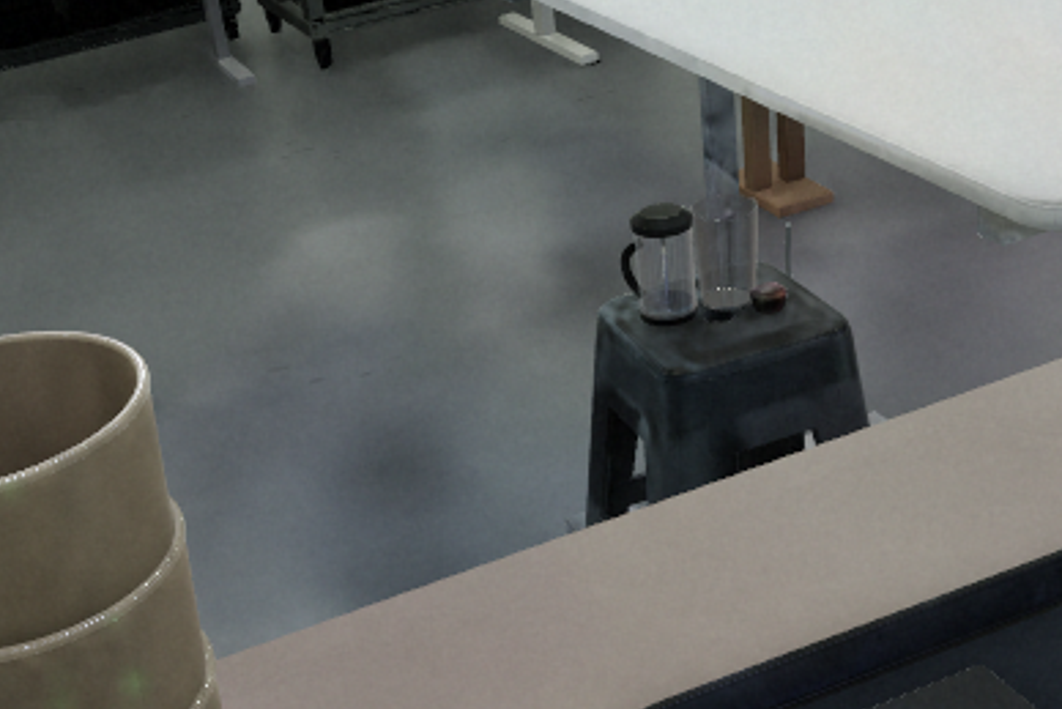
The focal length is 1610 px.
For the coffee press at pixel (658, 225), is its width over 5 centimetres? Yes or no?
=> yes
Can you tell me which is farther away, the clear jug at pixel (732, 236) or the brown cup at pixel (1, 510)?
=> the clear jug
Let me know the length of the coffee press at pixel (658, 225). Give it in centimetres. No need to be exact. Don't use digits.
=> fifteen centimetres
